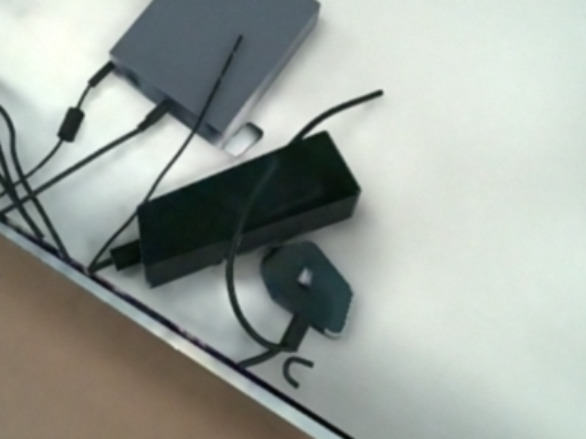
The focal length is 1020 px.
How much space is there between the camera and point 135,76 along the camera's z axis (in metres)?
1.000

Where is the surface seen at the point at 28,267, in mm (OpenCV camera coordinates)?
(-241, 43, 922)

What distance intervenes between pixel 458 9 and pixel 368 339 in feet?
1.306

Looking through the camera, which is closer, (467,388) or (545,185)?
(467,388)

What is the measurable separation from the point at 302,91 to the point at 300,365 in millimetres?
292

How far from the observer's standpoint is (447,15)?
3.617ft

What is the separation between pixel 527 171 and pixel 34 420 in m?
0.529

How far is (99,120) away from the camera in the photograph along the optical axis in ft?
3.299

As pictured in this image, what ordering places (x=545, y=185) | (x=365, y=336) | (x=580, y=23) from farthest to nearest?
1. (x=580, y=23)
2. (x=545, y=185)
3. (x=365, y=336)

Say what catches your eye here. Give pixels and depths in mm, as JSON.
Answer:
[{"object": "small computer", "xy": [193, 61], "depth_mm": 1004}, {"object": "big adapter", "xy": [303, 186], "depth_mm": 932}]

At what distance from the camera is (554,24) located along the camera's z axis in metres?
1.110

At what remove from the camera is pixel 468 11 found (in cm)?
110.8

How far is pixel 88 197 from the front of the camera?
3.173 ft

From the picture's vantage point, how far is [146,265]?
2.905 ft

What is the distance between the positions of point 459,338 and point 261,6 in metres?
0.390

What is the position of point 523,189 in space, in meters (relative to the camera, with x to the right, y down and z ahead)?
(0.228, -0.029, 1.014)

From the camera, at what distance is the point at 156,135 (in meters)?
1.004

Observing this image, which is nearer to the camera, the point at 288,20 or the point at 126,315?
the point at 126,315
